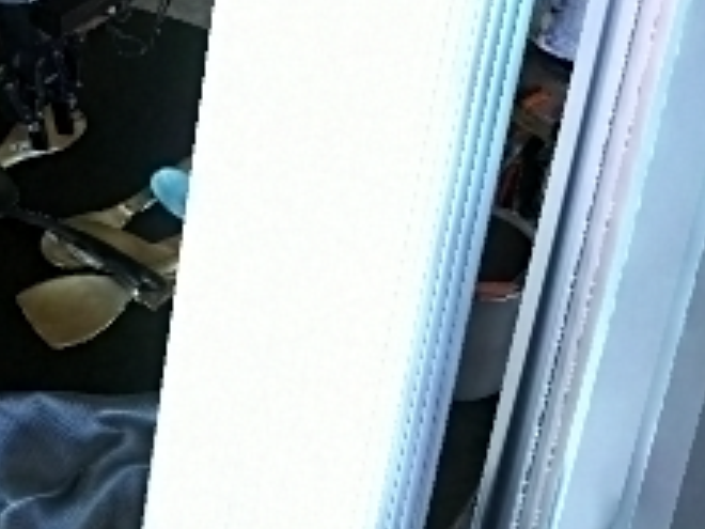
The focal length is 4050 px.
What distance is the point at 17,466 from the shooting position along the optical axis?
407.6 centimetres

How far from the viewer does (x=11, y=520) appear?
13.091ft

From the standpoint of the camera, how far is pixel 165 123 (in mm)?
4493

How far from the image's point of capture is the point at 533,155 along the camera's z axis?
4753 millimetres

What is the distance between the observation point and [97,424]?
13.496 feet

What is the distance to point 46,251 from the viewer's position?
4.30m

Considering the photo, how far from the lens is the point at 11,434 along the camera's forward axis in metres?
4.10

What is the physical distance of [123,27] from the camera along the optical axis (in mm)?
4602
